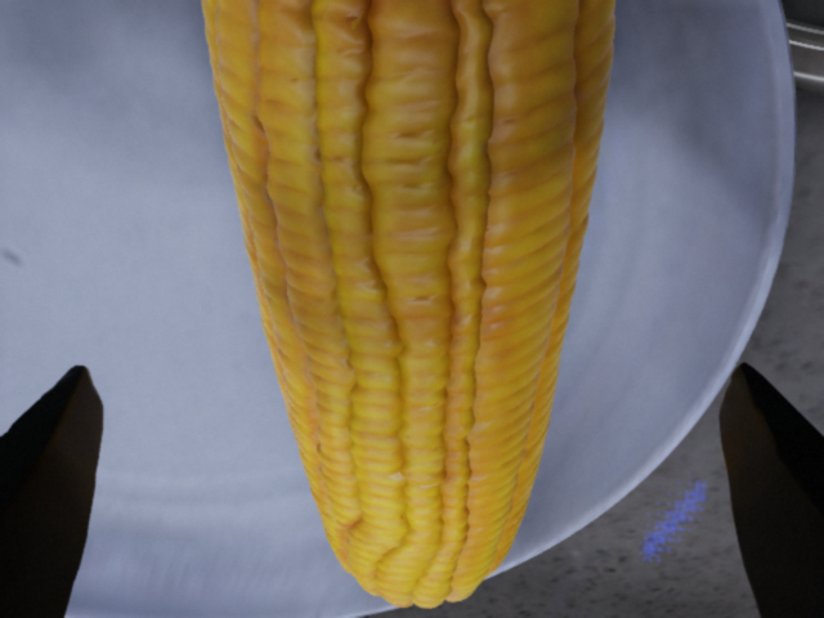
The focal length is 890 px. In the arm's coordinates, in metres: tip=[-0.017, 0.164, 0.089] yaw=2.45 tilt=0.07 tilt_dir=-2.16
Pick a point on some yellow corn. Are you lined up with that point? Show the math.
Yellow corn: at (383, 252)
Spot straight below the gripper: (415, 356)
Error right in the image ≈ -0.004 m
Error up in the image ≈ 0.017 m
Image right, in the arm's axes = (cos(yaw), sin(yaw)) = (cos(2.45), sin(2.45)) = (-0.770, 0.638)
Image up, in the arm's axes = (-sin(yaw), cos(yaw)) = (-0.638, -0.770)
Move = error right × image right + error up × image up = -0.004 × (-0.770, 0.638) + 0.017 × (-0.638, -0.770) = (-0.008, -0.016) m
Goal = tip + move = (-0.017, 0.164) + (-0.008, -0.016) = (-0.025, 0.148) m
Length of the move = √((-0.008)² + (-0.016)²) = 0.018 m
Lined up (within 0.02 m)? 0.018 < 0.02, so yes
